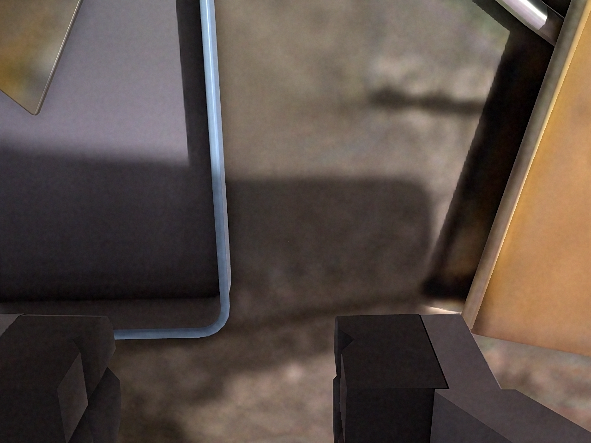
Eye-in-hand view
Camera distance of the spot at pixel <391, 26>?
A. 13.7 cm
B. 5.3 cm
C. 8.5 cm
A. 13.7 cm
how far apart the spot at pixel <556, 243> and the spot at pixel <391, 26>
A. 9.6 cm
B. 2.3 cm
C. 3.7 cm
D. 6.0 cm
D. 6.0 cm
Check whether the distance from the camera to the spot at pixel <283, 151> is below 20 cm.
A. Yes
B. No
A. Yes
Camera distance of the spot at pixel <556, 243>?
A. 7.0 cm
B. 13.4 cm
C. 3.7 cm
B. 13.4 cm
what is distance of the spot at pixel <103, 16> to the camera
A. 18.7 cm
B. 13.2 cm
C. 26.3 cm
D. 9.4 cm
B. 13.2 cm
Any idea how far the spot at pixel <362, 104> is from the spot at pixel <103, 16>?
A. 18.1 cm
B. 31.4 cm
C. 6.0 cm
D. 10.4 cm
C. 6.0 cm
